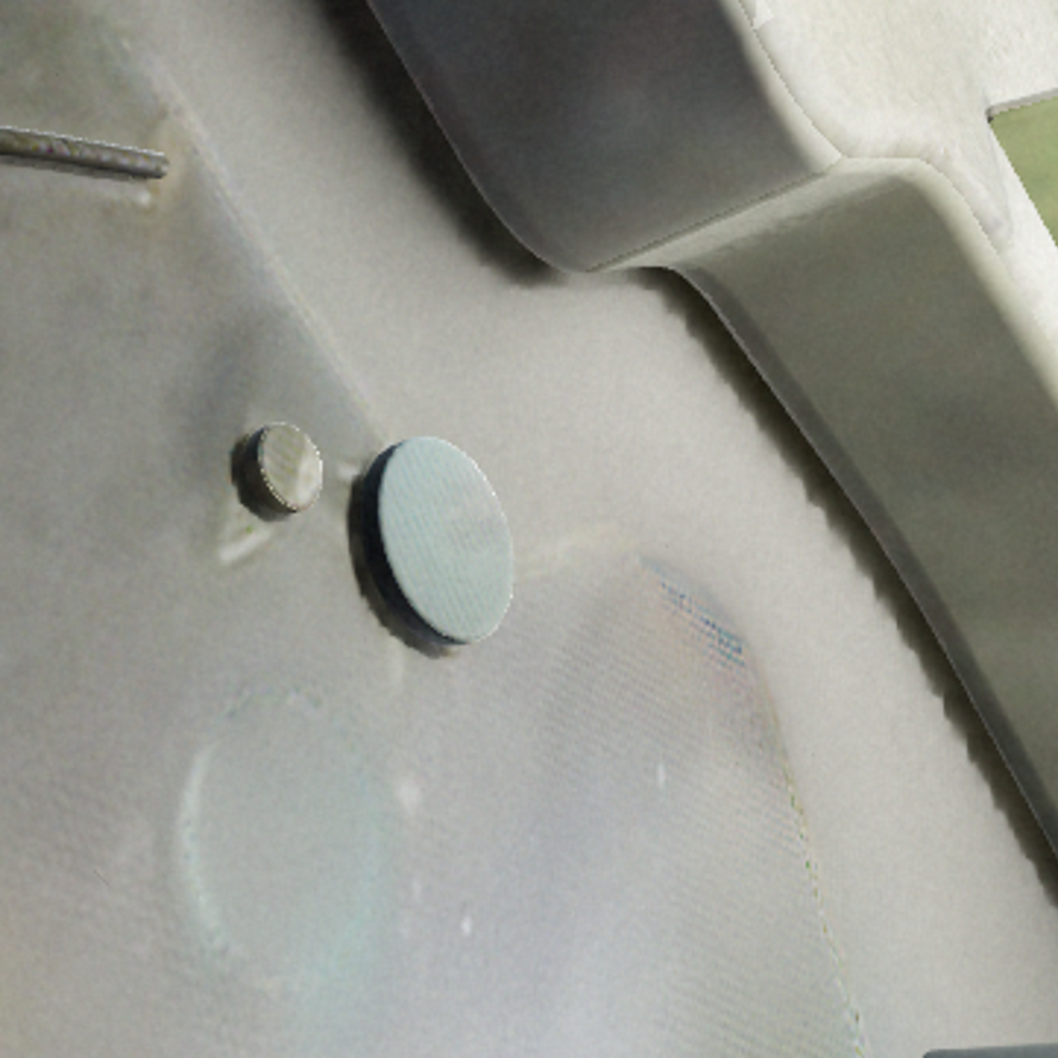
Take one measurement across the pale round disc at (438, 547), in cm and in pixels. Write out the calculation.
Physical size ~ 2.1 cm
Endpoints: (402, 439), (469, 641)
Size in pixels = sqrt((469 - 402)**2 + (641 - 439)**2) = 213 px
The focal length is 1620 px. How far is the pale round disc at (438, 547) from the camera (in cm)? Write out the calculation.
Depth = focal length * physical size / size in pixels = 1620 * 2.1 / 213 = 16.0 cm
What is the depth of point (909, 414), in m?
0.218
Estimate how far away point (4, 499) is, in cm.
12.3
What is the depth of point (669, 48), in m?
0.159
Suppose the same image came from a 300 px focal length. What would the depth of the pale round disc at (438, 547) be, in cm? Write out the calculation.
Depth = focal length * physical size / size in pixels = 300 * 2.1 / 213 = 3.0 cm
